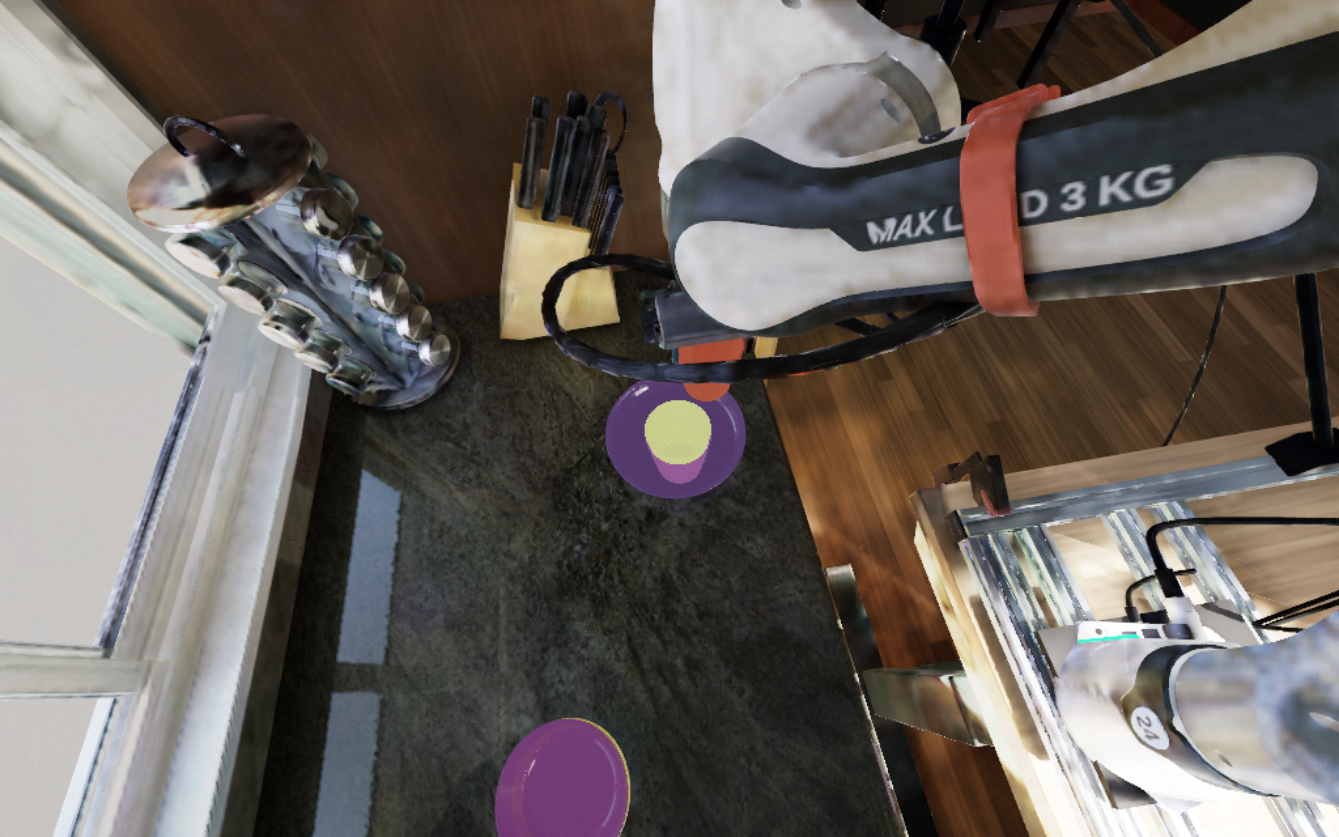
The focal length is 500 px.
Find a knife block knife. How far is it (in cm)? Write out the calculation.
Pixel: (552, 208)
Edge pixels: (549, 222), (567, 116)
Size in pixels = √((567 - 549)² + (222 - 116)²) = 108 px
Real size ≈ 12.3 cm
Depth = focal length · real size / size in pixels = 500 · 12.3 / 108 = 56.9 cm
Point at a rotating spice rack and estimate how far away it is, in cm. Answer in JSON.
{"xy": [222, 177], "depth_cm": 45.5}
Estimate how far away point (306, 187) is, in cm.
50.4
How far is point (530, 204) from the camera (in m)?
0.592
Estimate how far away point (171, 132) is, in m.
0.450
